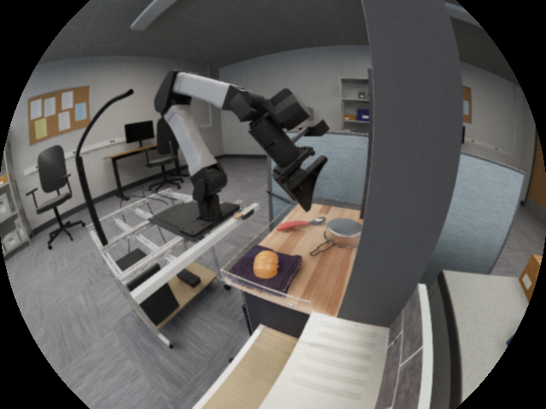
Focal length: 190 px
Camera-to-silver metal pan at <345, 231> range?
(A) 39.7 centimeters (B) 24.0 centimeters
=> A
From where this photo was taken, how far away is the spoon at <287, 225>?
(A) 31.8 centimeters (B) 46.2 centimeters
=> B
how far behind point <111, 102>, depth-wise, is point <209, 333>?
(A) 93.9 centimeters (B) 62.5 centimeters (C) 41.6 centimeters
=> C
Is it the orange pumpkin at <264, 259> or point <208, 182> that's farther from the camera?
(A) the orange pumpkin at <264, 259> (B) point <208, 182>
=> B
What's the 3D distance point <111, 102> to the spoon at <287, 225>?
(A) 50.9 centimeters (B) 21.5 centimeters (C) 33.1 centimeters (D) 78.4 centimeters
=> A
